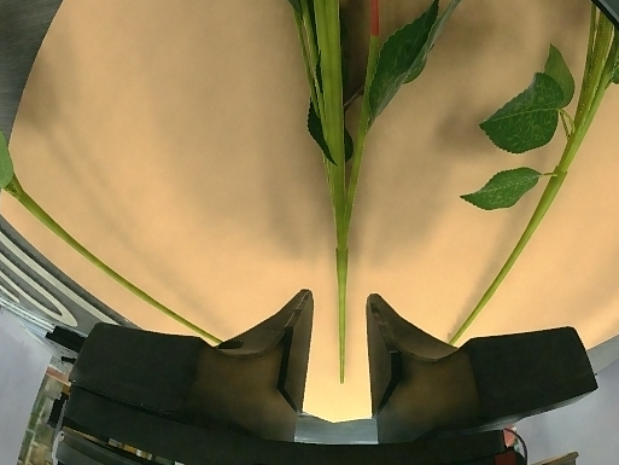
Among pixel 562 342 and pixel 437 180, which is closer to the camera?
pixel 562 342

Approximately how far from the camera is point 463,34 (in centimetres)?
7.9

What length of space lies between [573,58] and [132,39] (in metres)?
0.17

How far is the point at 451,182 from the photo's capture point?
0.403 ft

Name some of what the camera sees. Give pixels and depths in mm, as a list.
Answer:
- cream wavy strip [64,319]: 303 mm

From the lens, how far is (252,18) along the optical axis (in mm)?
84

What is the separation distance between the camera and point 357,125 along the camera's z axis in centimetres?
11.0

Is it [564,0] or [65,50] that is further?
[65,50]

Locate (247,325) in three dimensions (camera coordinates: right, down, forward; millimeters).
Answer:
(-49, 73, 229)

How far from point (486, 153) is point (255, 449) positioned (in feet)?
0.42

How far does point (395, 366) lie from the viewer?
2.90 inches

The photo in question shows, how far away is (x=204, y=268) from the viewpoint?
18.2 centimetres

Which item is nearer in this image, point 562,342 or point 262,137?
point 562,342

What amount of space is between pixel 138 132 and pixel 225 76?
5.1 cm

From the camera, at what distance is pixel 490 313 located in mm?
195

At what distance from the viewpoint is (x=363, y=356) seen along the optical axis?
254 mm

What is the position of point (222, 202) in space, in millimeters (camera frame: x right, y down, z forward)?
(-42, -14, 143)

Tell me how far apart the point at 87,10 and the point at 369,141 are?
133 mm
